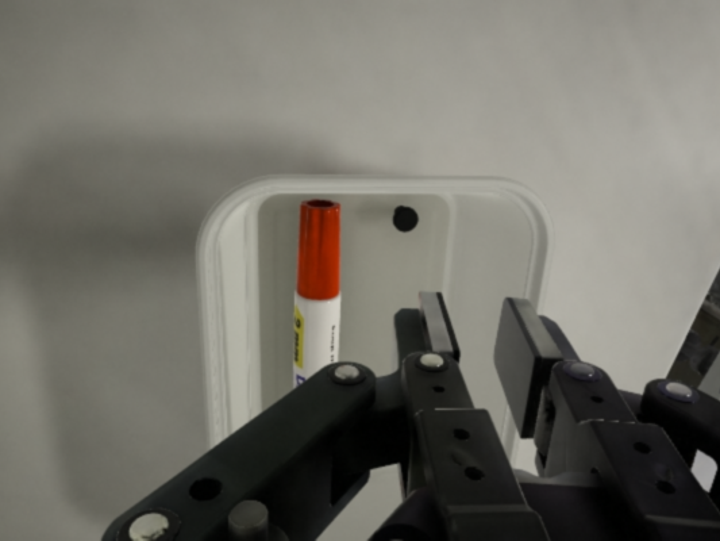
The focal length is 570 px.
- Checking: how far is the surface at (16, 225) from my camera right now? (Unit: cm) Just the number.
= 20.9
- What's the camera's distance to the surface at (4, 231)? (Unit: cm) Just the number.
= 20.9
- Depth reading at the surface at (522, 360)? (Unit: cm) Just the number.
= 13.7
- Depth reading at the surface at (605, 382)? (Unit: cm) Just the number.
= 11.6
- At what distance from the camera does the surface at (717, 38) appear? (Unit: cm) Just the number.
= 23.1
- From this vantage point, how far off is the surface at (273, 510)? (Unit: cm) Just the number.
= 9.0
